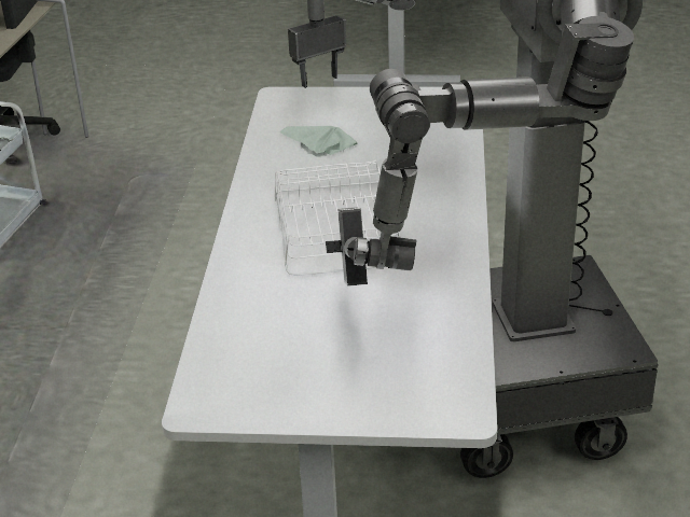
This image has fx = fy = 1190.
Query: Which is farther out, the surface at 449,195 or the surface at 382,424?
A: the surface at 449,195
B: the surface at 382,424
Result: A
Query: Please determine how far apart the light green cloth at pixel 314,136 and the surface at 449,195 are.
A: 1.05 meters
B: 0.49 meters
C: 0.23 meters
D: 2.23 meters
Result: B
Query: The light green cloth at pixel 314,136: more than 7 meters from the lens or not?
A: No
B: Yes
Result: A
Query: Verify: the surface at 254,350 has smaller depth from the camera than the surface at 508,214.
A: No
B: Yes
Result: B
